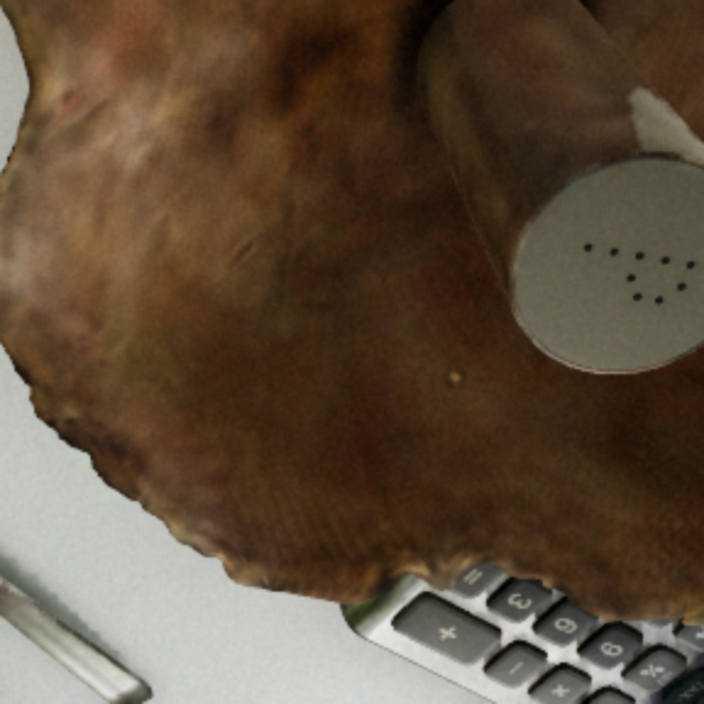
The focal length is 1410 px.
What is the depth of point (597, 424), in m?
0.27
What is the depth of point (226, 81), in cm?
24.3
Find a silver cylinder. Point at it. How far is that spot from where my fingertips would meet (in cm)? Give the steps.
Where the fingertips would meet: at (285, 534), depth ≈ 9.9 cm
Silver cylinder: at (497, 91), depth ≈ 21.1 cm
Ahead = object depth - fingertip depth = 21.1 - 9.9 = 11.2 cm
Right of the fingertips ≈ 4.1 cm
Down from the fingertips ≈ -5.2 cm
Total distance = √(ahead² + right² + down²) = √(11.2² + 4.1² + (-5.2)²) = 13.0 cm
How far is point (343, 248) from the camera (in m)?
0.27
